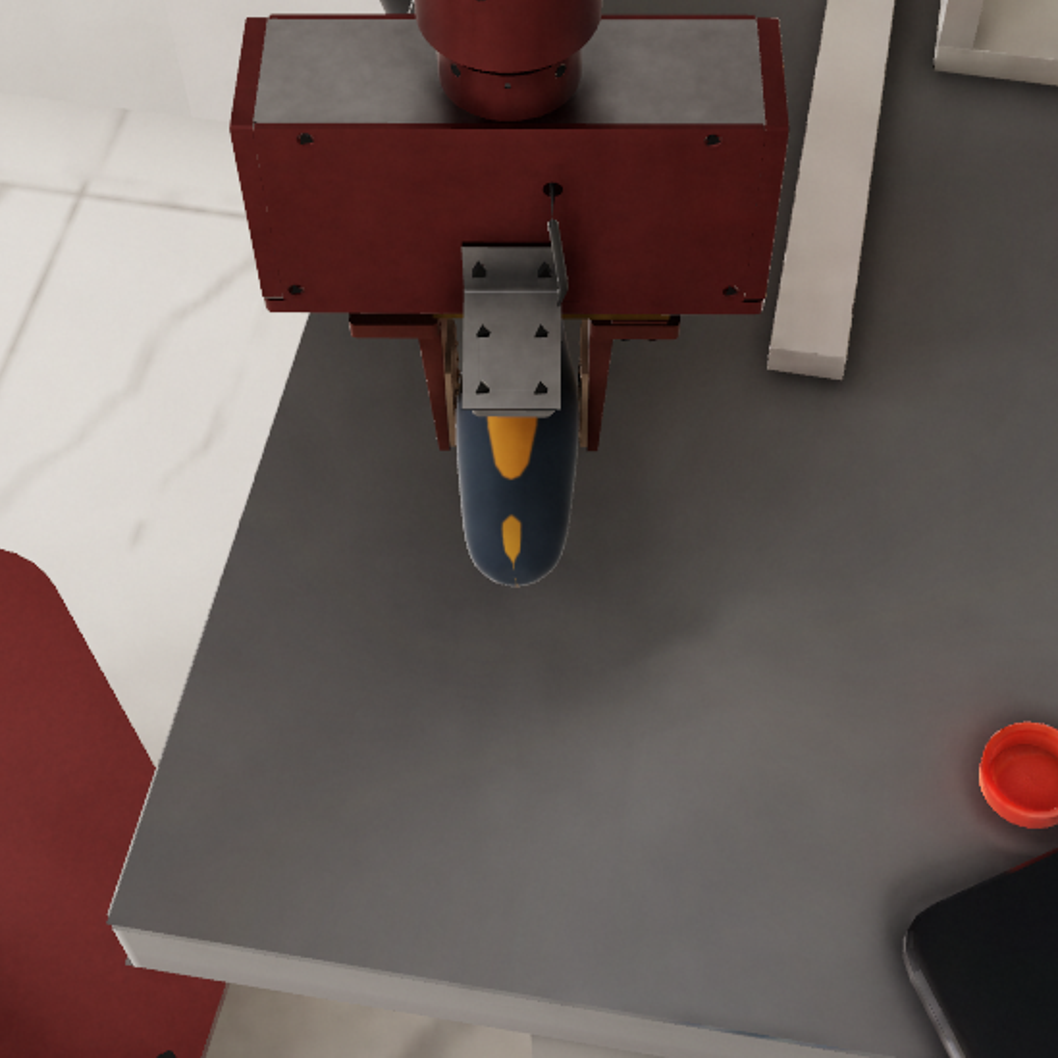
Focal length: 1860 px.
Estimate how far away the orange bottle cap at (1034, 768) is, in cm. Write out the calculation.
True size ≈ 3.5 cm
Edge pixels: (1009, 820), (1055, 728)
Size in pixels = √((1055 - 1009)² + (820 - 728)²) = 103 px
Depth = focal length × true size / size in pixels = 1860 × 3.5 / 103 = 63.2 cm
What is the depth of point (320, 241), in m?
0.504
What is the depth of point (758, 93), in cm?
47.5
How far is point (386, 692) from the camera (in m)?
0.644
